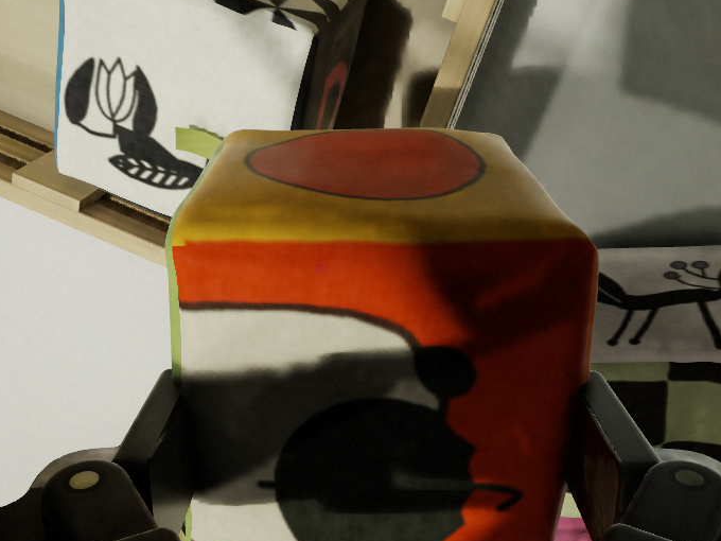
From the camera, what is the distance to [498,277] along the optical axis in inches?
5.34

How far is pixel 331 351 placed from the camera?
13.8 centimetres

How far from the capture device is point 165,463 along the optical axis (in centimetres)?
13.0

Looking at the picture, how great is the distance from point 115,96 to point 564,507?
0.212 m

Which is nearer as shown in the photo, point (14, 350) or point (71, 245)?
point (71, 245)

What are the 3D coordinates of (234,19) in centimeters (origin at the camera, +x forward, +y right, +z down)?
(22.9, -3.7, -7.3)

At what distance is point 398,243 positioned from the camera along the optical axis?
134 mm

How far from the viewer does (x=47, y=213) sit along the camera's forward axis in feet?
1.058

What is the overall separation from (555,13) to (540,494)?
194 millimetres

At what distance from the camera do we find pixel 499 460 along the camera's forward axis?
14.9 cm

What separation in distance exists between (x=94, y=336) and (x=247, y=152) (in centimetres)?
28.8

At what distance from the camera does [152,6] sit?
232 mm

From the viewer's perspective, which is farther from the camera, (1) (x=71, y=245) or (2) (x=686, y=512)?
(1) (x=71, y=245)

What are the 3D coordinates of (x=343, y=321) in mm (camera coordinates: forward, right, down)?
(136, -3, 9)

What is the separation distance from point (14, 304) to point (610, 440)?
14.98 inches

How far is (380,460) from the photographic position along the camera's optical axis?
148 millimetres

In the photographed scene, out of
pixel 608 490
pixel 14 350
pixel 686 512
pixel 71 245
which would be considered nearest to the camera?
pixel 686 512
